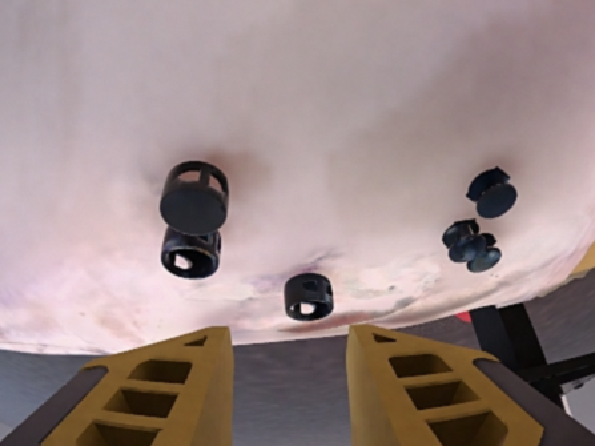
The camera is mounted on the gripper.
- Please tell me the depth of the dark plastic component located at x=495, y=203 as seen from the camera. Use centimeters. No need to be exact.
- 9 centimeters.
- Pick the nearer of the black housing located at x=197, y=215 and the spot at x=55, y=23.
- The spot at x=55, y=23.
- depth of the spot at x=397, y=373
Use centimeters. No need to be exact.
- 7 centimeters.
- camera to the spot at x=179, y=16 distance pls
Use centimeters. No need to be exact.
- 6 centimeters.
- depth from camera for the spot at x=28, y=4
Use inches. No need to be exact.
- 2 inches.
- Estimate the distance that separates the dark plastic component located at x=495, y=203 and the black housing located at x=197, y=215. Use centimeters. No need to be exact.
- 8 centimeters.
